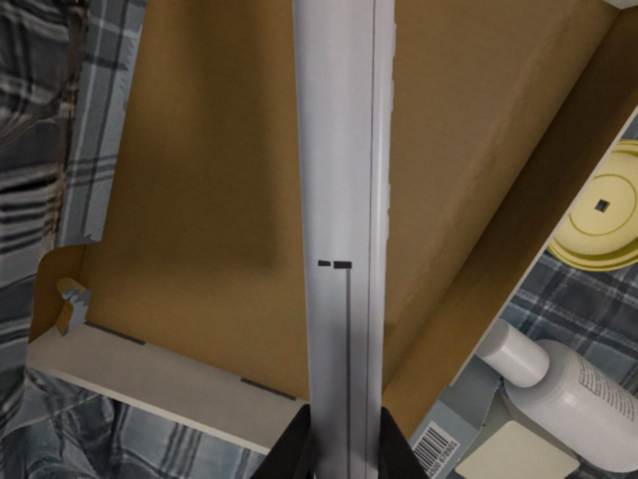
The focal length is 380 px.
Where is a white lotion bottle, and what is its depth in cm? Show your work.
Pixel: (610, 434)
Opposite edges: (559, 439), (607, 375)
Size in pixels = sqrt((607 - 559)**2 + (439 - 375)**2) = 80 px
Real size ~ 3.8 cm
Distance from the camera = focal length * real size / size in pixels = 380 * 3.8 / 80 = 18.1 cm
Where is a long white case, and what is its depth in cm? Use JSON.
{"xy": [331, 195], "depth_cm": 6.5}
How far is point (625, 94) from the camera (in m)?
0.13
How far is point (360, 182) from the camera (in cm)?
6.4
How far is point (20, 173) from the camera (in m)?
0.13
